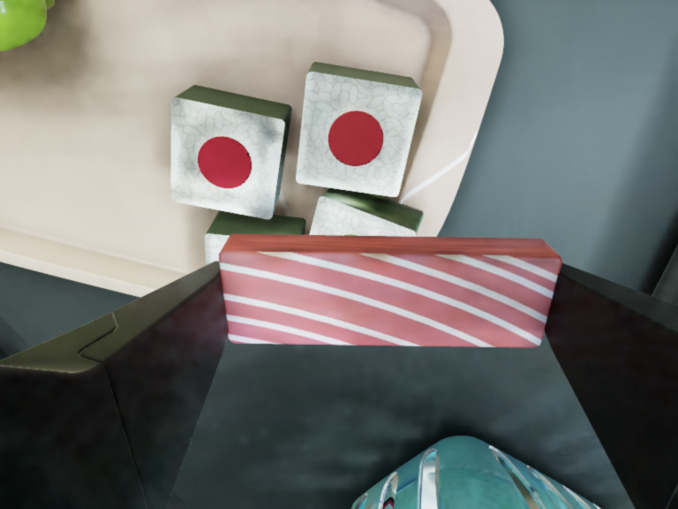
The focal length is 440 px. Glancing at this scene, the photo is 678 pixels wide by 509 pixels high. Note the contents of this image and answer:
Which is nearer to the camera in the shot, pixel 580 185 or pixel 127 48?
pixel 127 48

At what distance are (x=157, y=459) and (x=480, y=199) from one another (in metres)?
0.152

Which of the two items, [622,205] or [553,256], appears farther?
[622,205]

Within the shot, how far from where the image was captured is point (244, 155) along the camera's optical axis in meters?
0.149

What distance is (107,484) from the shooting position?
62 mm

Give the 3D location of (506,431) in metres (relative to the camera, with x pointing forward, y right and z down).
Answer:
(0.260, 0.098, 0.104)

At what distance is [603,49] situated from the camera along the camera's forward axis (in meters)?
0.154

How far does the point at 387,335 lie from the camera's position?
0.345 ft

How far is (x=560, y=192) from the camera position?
0.181 meters

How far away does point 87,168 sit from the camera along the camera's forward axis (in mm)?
177

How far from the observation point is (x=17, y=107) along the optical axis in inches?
6.49

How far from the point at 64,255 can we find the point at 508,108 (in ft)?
0.633

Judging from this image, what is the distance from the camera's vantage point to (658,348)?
0.071 m

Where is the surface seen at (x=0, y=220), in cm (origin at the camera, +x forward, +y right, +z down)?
(19.0, -14.6, -1.5)

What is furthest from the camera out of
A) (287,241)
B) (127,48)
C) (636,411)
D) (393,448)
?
(393,448)

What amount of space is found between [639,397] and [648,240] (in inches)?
5.77

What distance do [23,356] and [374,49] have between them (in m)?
0.137
